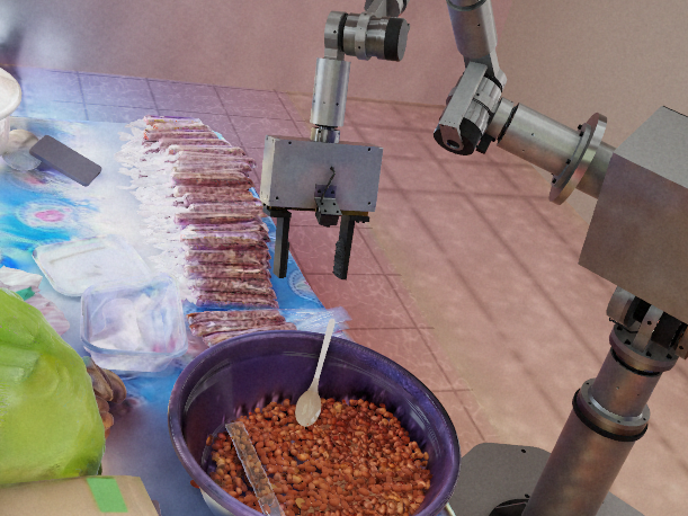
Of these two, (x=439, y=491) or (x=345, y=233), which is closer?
(x=439, y=491)

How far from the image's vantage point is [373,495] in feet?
3.595

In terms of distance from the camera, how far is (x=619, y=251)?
59.15 inches

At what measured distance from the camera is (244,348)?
3.863 feet

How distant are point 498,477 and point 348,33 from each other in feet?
4.298

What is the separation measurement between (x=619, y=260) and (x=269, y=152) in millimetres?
684

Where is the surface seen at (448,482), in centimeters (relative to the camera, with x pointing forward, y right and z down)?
(103.7, 11.8, 25.4)

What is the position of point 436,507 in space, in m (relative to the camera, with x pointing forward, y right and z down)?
(1.000, 0.101, 0.272)

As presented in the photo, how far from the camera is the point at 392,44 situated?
108.0cm

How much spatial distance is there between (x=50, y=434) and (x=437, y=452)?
454 millimetres

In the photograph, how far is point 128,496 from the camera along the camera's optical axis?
3.213ft

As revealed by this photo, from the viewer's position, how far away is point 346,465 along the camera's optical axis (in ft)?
3.718

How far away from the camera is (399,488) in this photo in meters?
1.073

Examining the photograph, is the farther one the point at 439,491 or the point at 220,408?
the point at 220,408

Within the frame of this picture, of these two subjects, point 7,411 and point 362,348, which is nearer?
point 7,411

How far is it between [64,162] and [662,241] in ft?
3.301

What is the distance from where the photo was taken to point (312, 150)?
1.123 metres
